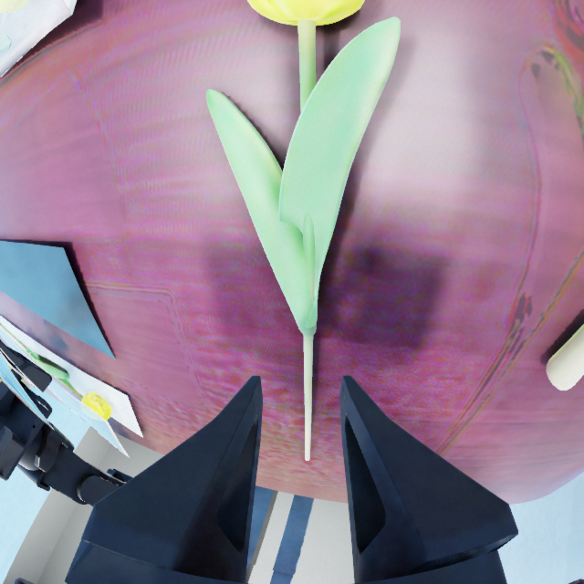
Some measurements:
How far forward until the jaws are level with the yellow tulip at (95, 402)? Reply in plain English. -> Roughly 10.6 centimetres.
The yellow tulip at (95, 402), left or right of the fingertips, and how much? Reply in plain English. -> Just about 24.0 centimetres left.
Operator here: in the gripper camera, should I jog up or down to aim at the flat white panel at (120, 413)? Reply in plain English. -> Go down.
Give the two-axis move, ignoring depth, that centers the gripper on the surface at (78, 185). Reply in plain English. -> 12.5 centimetres left and 7.5 centimetres up.
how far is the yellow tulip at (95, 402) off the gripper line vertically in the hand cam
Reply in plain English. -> Offset is 16.5 centimetres down.
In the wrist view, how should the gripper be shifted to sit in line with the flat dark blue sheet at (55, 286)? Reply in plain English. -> I'd say 19.6 centimetres left and 0.0 centimetres up.
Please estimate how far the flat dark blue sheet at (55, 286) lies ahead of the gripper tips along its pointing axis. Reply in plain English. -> I'd say 8.4 centimetres.
